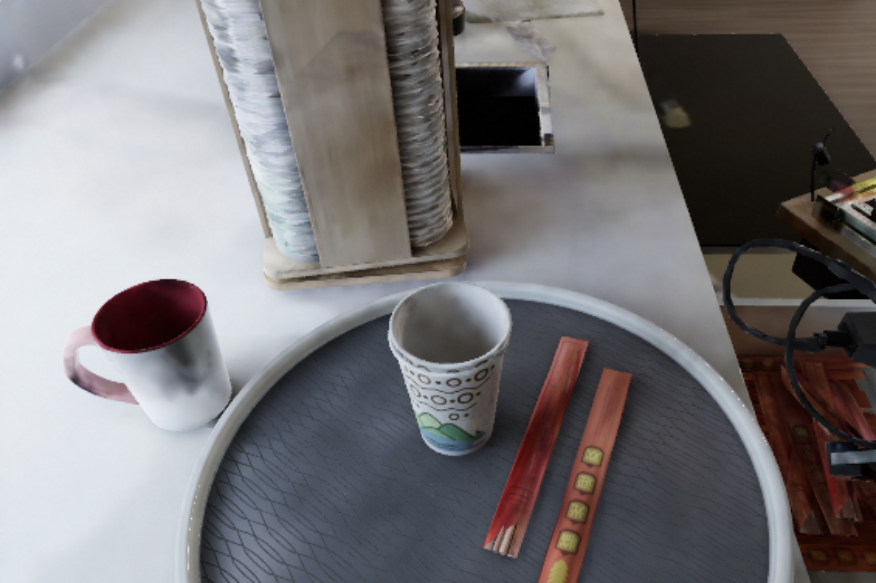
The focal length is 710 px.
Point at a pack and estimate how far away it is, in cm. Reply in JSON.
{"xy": [562, 371], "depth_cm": 62.4}
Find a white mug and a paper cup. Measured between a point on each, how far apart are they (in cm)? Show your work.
White mug: at (179, 346), depth ≈ 55.2 cm
Paper cup: at (447, 337), depth ≈ 56.5 cm
Gap in the image plane ≈ 20.9 cm
Depth gap = 56.5 − 55.2 = 1.3 cm
Distance = √(gap in the image plane² + depth gap²) = √(20.9² + 1.3²) = 20.9 cm
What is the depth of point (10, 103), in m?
1.09
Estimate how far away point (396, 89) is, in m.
0.63
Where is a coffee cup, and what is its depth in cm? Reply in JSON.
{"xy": [450, 411], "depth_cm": 51.7}
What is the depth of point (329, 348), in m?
0.66
